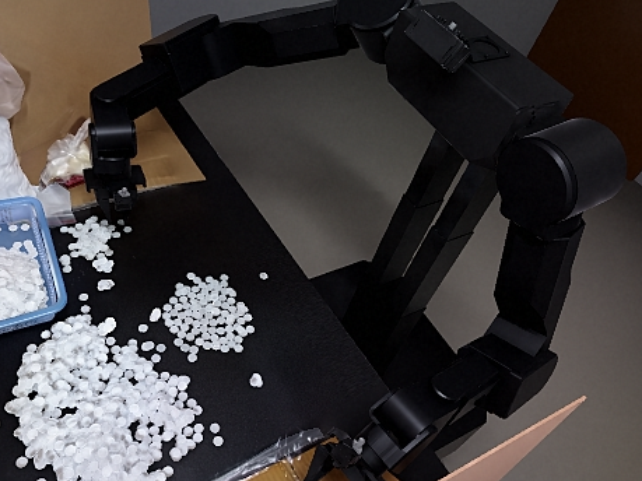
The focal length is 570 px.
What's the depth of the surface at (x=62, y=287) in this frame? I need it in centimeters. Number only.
92.4

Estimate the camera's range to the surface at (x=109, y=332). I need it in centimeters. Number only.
95.5

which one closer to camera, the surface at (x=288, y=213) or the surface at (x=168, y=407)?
surface at (x=168, y=407)

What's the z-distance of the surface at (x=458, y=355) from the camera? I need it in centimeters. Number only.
92.8

